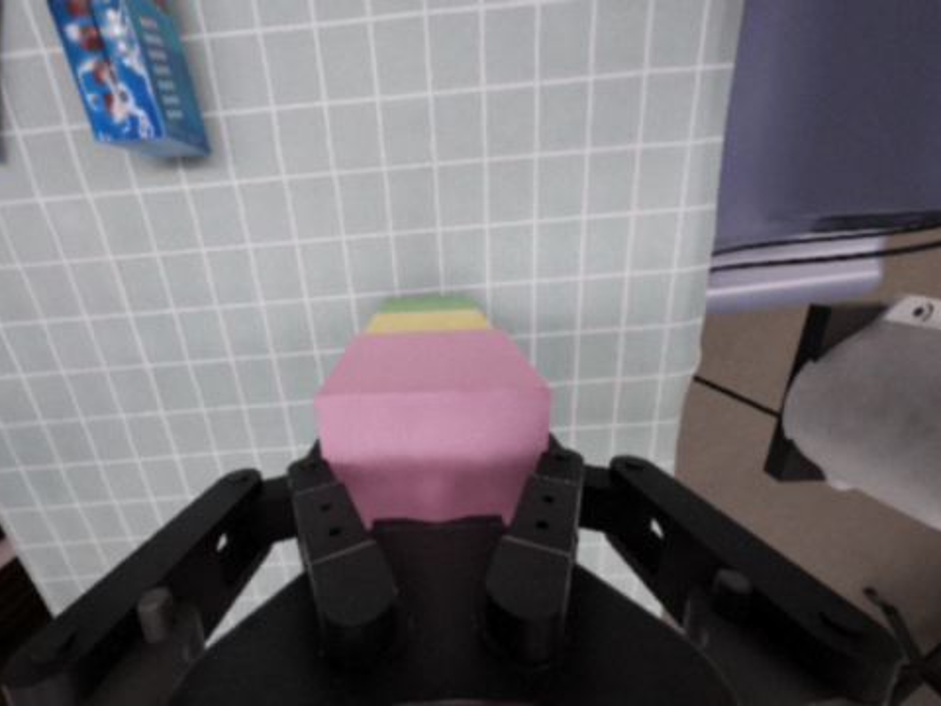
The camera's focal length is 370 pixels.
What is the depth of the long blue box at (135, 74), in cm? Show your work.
Physical span ≈ 7.1 cm
Edges: (78, 91), (185, 61)
Apparent span = sqrt((185 - 78)^2 + (91 - 61)^2) = 111 px
Distance = focal length * physical span / apparent span = 370 * 7.1 / 111 = 23.7 cm
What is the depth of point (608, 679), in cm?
5.2
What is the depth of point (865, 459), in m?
0.29
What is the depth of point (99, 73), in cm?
22.0
